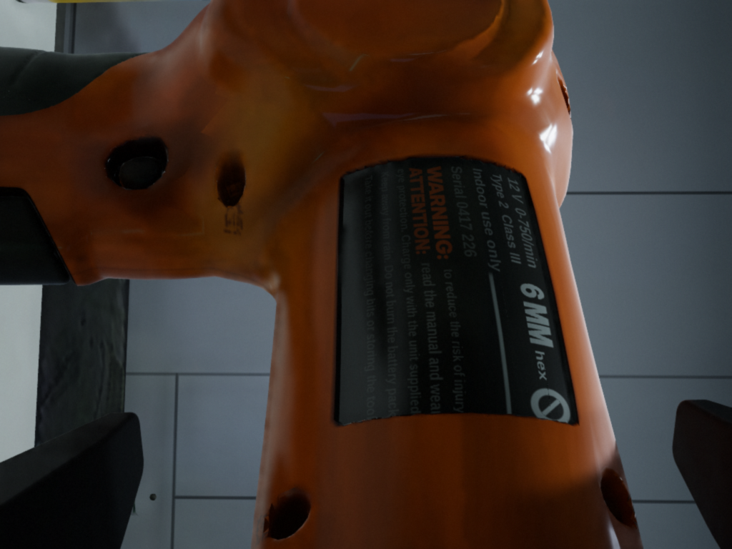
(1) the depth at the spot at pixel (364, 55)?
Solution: 0.104m, roughly.
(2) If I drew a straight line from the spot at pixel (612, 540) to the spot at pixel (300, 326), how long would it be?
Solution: The distance is about 0.047m.
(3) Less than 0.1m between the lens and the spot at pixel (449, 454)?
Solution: yep
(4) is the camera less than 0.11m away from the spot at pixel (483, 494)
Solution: yep
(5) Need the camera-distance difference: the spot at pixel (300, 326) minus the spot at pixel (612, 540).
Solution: The spot at pixel (300, 326) is 0.021m farther back.
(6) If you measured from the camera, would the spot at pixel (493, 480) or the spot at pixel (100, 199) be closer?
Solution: The spot at pixel (493, 480), I think.
